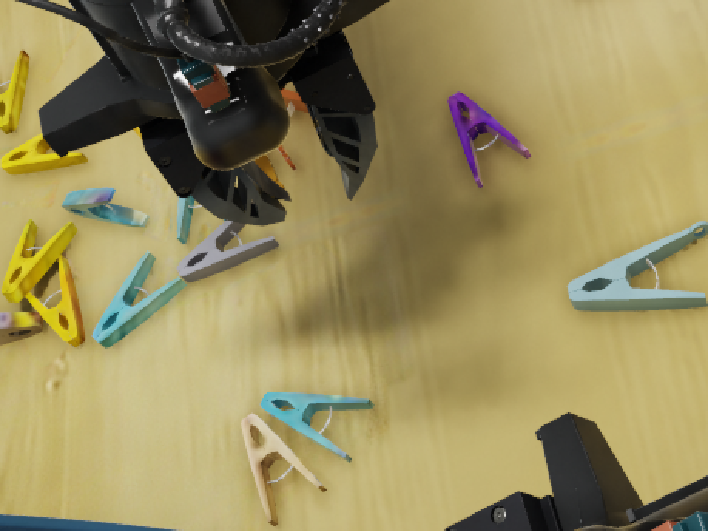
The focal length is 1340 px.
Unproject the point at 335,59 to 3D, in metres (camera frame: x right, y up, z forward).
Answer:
(-0.007, 0.077, 0.502)

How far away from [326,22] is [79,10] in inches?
4.03

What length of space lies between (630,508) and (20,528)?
300 mm

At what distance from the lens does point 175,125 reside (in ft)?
1.675

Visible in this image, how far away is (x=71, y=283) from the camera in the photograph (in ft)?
2.411

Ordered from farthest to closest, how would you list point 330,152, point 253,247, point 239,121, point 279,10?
point 253,247
point 330,152
point 279,10
point 239,121

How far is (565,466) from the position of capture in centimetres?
41.1

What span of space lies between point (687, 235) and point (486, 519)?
0.241m

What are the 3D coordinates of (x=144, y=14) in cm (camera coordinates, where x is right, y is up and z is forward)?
(-6.8, 8.1, 43.2)

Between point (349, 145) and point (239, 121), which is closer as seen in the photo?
point (239, 121)

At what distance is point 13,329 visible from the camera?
0.724 meters

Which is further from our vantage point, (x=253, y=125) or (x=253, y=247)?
(x=253, y=247)

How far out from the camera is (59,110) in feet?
1.659

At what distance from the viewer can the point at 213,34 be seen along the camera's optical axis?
1.423 feet

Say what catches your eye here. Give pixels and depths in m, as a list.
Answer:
- yellow clothespin (20, 267): 0.737 m
- beige clothespin (259, 471): 0.632 m
- pale blue clothespin (603, 283): 0.615 m
- purple clothespin (465, 127): 0.679 m

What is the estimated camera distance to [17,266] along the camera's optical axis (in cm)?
73.7

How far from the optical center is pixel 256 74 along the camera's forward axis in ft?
1.434

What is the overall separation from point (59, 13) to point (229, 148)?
7.9cm
